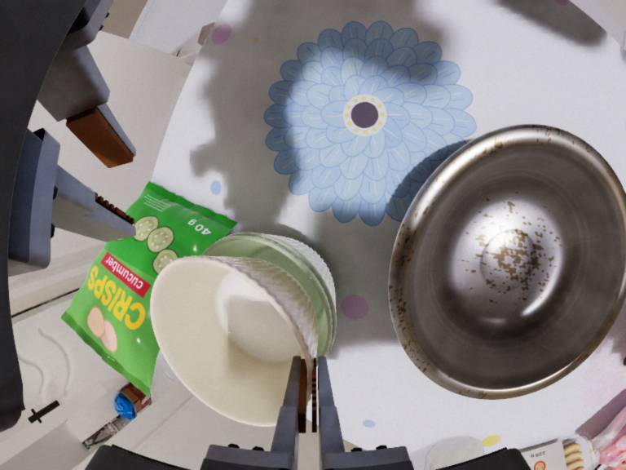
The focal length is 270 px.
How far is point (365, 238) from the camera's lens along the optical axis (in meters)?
0.218

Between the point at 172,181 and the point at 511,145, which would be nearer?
the point at 511,145

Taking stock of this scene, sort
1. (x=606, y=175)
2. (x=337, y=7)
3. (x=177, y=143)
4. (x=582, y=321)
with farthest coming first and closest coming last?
1. (x=177, y=143)
2. (x=337, y=7)
3. (x=582, y=321)
4. (x=606, y=175)

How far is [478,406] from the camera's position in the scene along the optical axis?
0.692ft

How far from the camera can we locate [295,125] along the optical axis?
0.217 meters

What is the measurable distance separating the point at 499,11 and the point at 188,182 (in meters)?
0.345

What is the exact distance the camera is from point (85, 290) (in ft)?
0.668

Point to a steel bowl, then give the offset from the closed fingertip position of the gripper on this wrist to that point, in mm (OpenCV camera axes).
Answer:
(535, 282), offset (180, -31, 33)

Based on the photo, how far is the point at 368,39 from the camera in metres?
0.181

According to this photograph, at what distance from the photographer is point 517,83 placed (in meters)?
0.149

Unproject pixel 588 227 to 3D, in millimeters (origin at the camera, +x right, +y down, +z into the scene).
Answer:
(200, -6, 125)

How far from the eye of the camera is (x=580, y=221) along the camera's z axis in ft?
0.429

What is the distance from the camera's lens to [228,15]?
0.697 ft

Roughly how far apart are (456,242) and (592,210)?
0.111 metres

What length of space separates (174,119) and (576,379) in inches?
21.09

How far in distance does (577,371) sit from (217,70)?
497 mm

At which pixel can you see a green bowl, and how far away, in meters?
[321, 268], 0.194 meters

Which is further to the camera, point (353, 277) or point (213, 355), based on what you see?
point (353, 277)

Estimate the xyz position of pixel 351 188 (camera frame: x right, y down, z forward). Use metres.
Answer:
(0.031, -0.037, 0.213)

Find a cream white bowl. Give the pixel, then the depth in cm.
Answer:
(258, 327), 18.9 cm
